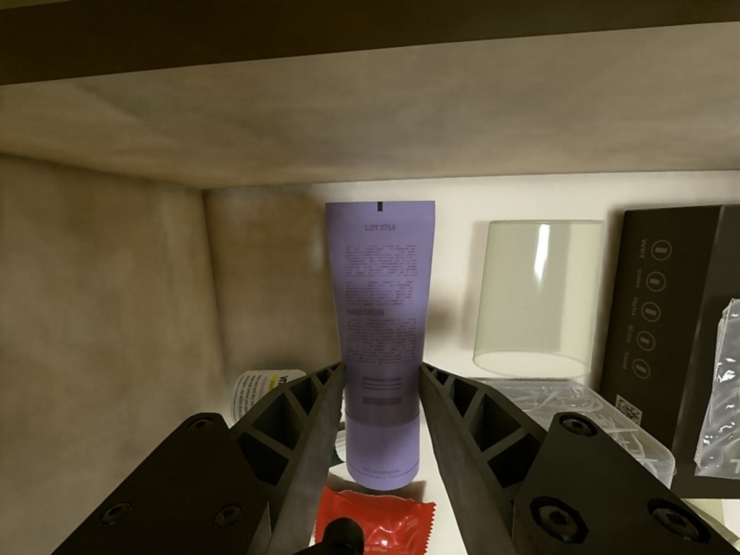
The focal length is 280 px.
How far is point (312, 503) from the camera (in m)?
0.06
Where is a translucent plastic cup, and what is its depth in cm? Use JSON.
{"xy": [551, 267], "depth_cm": 11.7}
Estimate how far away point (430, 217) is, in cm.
11.1
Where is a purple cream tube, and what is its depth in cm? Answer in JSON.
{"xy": [383, 277], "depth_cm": 10.6}
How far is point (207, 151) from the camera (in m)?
0.08
